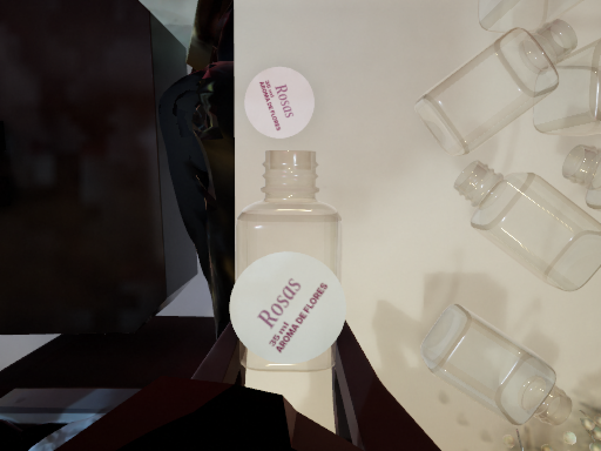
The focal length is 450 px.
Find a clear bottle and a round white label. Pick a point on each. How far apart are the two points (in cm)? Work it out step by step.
Clear bottle: pixel (282, 221), depth ≈ 11.3 cm
Round white label: pixel (281, 298), depth ≈ 11.5 cm
Gap across the image ≈ 2.0 cm
Depth gap = 11.5 − 11.3 = 0.2 cm
Total distance = √(gap across the image² + depth gap²) = √(2.0² + 0.2²) = 2.0 cm
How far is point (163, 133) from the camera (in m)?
0.42
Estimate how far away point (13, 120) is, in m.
0.77
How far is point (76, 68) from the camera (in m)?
0.75
